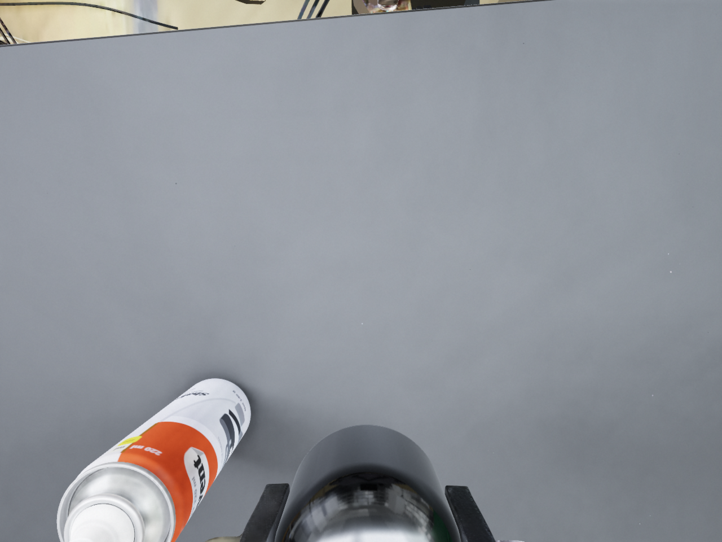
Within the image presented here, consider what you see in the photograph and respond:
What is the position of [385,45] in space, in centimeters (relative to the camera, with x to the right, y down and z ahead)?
(1.8, -16.8, 33.1)

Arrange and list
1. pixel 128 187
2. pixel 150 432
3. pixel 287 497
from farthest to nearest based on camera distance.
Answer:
pixel 128 187, pixel 150 432, pixel 287 497

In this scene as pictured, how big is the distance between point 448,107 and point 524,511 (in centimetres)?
31.1

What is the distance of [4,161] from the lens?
0.328 meters

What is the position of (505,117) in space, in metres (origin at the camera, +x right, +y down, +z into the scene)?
(0.108, -0.115, 0.334)

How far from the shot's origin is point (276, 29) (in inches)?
12.99

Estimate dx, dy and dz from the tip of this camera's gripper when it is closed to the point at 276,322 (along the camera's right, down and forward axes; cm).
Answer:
(-6.5, -3.9, 18.8)

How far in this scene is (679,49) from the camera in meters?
0.335

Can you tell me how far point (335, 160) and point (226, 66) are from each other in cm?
10.7

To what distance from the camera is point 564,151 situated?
1.098 ft

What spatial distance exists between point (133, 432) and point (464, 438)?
8.96 inches

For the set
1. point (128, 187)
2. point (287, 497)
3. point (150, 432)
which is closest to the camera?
point (287, 497)

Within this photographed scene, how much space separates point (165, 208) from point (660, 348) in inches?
15.27

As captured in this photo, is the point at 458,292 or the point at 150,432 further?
the point at 458,292

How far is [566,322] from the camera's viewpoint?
1.105ft

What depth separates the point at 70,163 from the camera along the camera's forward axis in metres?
0.329

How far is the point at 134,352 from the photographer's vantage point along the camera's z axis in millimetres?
332

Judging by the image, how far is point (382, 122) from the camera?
332 mm

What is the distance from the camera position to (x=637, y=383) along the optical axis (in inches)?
13.33

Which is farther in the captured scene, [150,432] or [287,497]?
[150,432]

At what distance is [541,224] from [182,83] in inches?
11.34

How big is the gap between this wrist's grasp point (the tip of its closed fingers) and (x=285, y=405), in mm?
199

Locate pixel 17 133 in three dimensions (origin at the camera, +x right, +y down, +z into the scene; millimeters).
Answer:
(-253, -101, 328)

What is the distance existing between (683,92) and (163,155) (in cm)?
39.3

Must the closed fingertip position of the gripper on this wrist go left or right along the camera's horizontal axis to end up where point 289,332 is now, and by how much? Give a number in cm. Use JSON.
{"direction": "left", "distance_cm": 5.5}

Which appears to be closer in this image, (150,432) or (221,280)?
(150,432)

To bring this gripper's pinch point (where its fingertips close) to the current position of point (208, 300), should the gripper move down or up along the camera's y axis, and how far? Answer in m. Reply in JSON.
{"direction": "up", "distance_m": 0.056}
